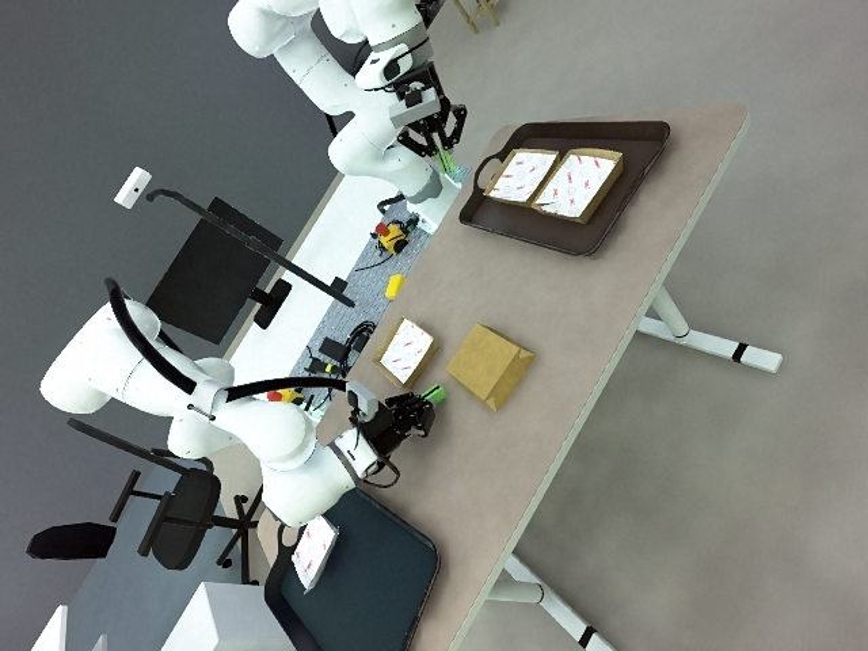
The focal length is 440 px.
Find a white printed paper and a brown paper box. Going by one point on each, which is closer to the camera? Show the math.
White printed paper: pixel (319, 549), depth ≈ 89.9 cm
Brown paper box: pixel (497, 361), depth ≈ 77.7 cm
Depths: 77.7 < 89.9
Closer to the camera: brown paper box
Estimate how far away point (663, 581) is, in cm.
125.6
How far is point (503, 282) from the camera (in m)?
0.906
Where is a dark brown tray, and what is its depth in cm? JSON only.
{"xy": [631, 134], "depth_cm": 84.2}
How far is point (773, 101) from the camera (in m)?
1.695
